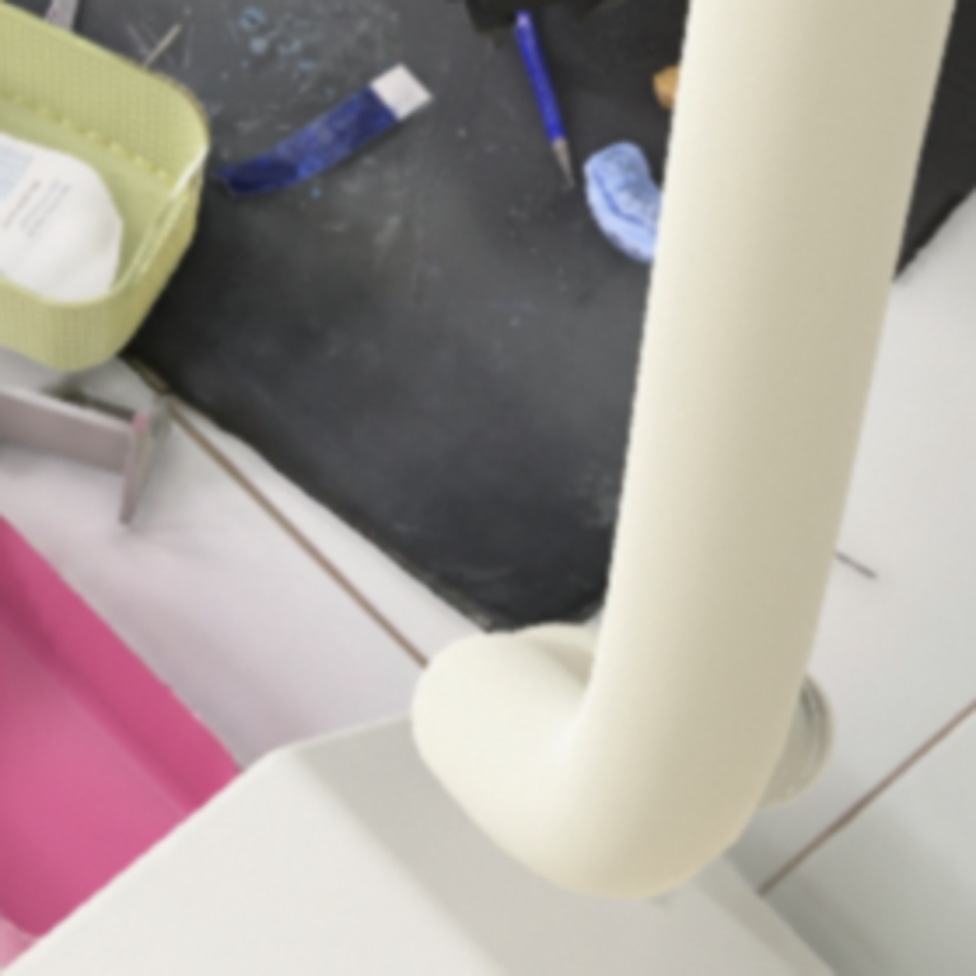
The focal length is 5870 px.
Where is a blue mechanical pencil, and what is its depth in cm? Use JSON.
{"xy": [533, 43], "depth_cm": 255.5}
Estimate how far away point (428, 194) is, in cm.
253.3
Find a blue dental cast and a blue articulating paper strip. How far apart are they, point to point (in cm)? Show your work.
Blue dental cast: pixel (631, 197), depth: about 250.0 cm
Blue articulating paper strip: pixel (337, 138), depth: about 253.8 cm
Difference in the image plane: about 12.7 cm
Depth difference = 253.8 - 250.0 = 3.8 cm
Total distance = sqrt(difference in the image plane^2 + depth difference^2) = sqrt(12.7^2 + 3.8^2) = 13.3 cm
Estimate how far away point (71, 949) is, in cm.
217.8
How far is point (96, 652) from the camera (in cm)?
239.2
